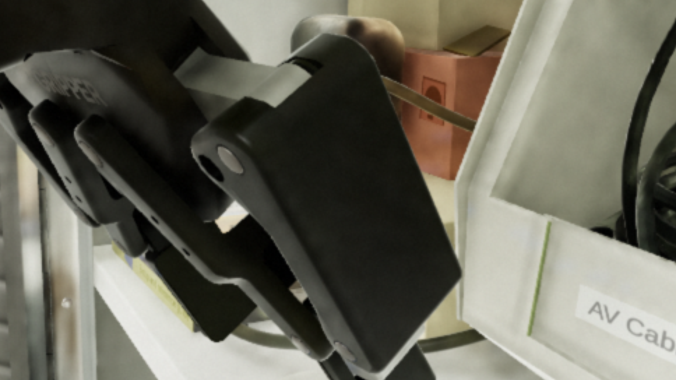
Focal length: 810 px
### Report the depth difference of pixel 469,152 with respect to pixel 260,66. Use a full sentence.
The front-to-back separation from pixel 260,66 back to pixel 469,152 is 19.1 centimeters.

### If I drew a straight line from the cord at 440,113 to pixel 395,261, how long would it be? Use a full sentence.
Pixel 395,261 lies at a distance from the cord at 440,113 of about 29.5 centimeters.

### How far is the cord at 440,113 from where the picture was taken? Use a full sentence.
From where the picture was taken, the cord at 440,113 is about 43.0 centimeters away.

